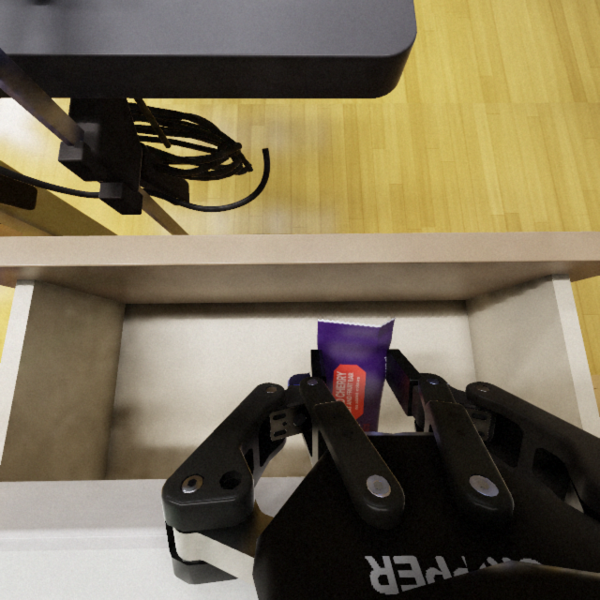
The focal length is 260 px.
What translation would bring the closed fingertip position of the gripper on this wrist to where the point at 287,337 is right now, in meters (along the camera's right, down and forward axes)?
(-0.047, -0.002, 0.097)

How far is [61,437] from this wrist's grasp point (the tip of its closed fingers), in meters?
0.223

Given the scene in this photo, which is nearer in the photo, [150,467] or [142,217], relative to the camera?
[150,467]

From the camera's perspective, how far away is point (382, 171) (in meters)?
1.080

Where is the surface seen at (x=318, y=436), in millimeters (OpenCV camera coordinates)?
(6, 48, 92)

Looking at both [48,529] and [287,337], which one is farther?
[287,337]

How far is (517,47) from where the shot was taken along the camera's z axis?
47.55 inches

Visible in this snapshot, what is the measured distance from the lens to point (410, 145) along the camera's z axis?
3.623 feet

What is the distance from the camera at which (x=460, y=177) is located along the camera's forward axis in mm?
1077

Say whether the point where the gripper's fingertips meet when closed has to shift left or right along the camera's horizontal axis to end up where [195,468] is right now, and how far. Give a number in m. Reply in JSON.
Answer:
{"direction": "left", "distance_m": 0.063}

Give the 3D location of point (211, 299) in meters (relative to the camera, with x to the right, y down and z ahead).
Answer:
(-0.086, 0.000, 0.252)

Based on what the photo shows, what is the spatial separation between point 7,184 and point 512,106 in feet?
5.539

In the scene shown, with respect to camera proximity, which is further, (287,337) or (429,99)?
(429,99)

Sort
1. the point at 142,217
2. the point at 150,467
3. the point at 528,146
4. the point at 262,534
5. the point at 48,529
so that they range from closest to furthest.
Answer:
1. the point at 262,534
2. the point at 48,529
3. the point at 150,467
4. the point at 142,217
5. the point at 528,146

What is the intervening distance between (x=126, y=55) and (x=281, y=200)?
37.60 inches

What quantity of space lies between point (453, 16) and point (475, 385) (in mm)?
1908

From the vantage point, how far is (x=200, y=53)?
13.8 cm

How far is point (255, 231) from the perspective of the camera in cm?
102.6

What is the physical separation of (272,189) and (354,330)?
103.1cm

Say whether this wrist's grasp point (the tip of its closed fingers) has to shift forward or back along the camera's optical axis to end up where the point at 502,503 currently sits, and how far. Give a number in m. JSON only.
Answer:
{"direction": "back", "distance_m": 0.107}

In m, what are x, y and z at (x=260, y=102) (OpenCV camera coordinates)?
(-0.175, -0.867, 1.141)

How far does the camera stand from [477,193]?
106.4 cm

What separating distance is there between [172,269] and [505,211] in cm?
131.8

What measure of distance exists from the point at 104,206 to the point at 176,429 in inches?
45.34

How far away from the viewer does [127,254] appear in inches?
5.96

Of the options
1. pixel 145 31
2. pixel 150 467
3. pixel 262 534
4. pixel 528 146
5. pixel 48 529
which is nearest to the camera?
pixel 262 534

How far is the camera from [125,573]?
85 mm
